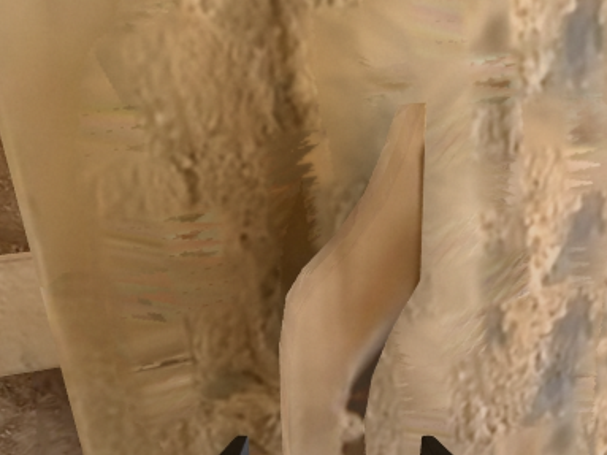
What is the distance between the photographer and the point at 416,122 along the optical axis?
14.6cm

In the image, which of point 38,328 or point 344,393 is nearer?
point 344,393

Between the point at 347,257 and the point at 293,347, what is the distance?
0.096 feet

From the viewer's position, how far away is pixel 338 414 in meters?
0.158

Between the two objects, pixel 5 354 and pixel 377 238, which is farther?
pixel 5 354

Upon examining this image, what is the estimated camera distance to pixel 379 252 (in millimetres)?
151

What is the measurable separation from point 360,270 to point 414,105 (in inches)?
1.87

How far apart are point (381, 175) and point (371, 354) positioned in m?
0.051

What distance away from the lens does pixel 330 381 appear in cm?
15.6

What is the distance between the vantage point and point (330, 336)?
15.3 cm

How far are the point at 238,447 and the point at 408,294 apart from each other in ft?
0.200

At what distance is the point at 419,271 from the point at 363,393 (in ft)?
0.128

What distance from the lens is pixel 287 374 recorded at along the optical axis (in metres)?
0.154

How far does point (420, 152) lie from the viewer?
0.485 feet

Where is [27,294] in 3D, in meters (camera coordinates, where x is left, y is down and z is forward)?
(0.177, 0.043, 0.360)

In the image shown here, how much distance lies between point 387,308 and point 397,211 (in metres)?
0.028

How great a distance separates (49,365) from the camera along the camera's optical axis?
0.370 metres

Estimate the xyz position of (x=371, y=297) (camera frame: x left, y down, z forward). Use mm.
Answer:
(-19, 20, 153)

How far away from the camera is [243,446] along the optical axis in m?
0.136

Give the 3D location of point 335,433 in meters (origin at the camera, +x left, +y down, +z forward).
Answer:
(-0.009, 0.060, 0.159)

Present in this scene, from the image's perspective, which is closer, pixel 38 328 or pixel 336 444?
pixel 336 444
